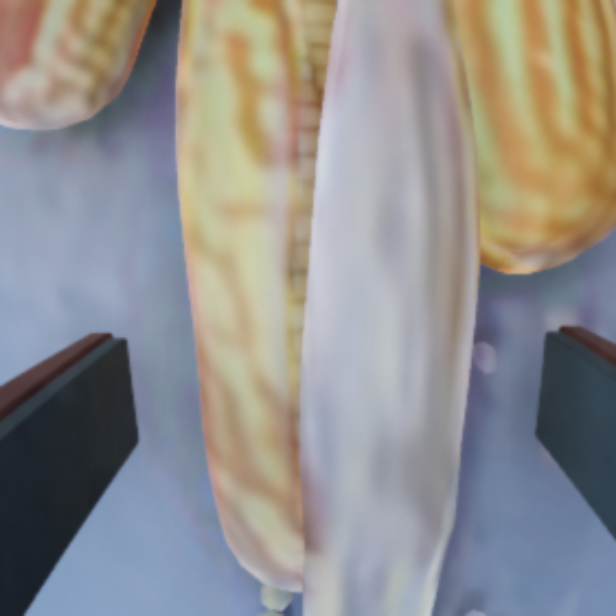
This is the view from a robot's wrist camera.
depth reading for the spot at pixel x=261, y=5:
9.7 centimetres.
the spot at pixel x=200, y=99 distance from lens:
10.0 centimetres.
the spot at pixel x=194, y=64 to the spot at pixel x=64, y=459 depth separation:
3.1 centimetres.
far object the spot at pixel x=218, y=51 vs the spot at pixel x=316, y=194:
The spot at pixel x=218, y=51.
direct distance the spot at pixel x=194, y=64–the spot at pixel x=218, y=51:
0.6 centimetres.
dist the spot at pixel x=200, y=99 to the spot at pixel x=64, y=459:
6.3 centimetres.
